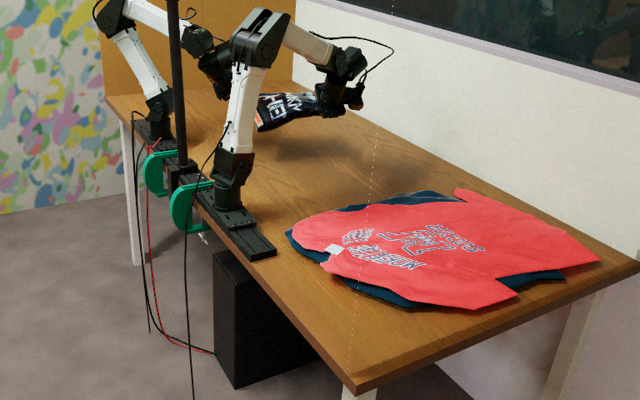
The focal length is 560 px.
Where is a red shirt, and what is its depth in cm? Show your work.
Position in the image: (479, 252)
Edge pixels: (297, 223), (573, 265)
Size in pixels = √((573 − 297)² + (265 − 223)²) = 279 px
True size ≈ 60.9 cm
Depth = focal length × true size / size in pixels = 560 × 60.9 / 279 = 122.2 cm
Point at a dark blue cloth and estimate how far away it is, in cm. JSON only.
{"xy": [402, 302], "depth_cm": 105.8}
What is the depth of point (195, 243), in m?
2.602
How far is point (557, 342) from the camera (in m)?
1.528
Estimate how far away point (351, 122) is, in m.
2.041
